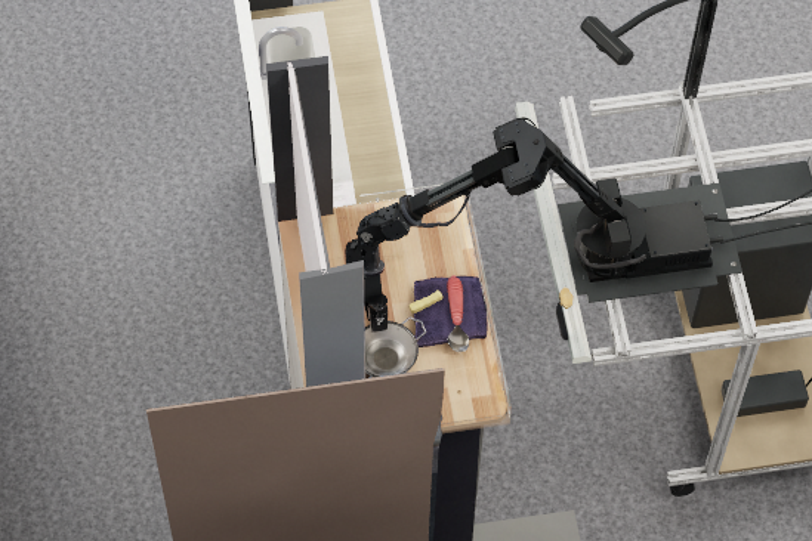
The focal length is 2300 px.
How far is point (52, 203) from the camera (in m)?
4.26
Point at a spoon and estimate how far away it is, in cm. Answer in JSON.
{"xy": [454, 342], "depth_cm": 343.2}
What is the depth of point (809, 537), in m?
3.95
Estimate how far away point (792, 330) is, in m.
3.48
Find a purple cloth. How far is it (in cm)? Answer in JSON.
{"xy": [440, 325], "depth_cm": 344.8}
